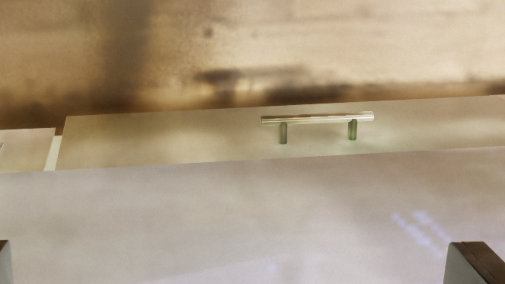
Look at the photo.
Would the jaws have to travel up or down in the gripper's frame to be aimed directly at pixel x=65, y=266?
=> down
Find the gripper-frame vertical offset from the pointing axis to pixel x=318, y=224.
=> down by 3.2 cm
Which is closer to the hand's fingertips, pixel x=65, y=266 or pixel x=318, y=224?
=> pixel x=65, y=266
